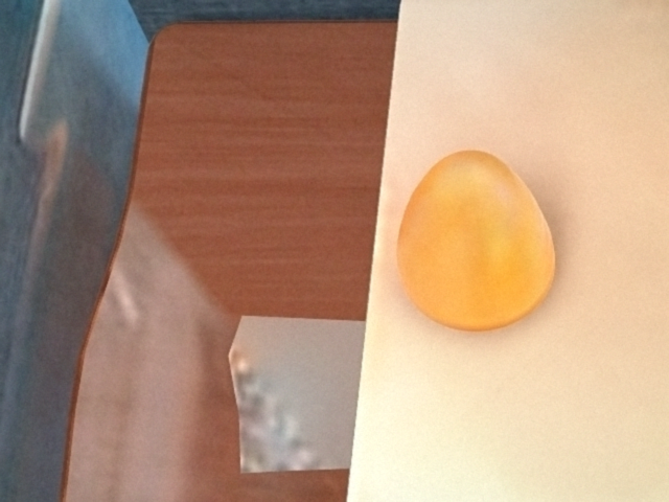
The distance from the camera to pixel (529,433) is 0.290 metres.
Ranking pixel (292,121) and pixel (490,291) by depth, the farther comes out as pixel (292,121).
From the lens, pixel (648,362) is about 0.293 metres away.
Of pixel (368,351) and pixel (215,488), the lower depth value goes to pixel (368,351).
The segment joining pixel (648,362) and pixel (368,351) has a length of 0.064 metres.
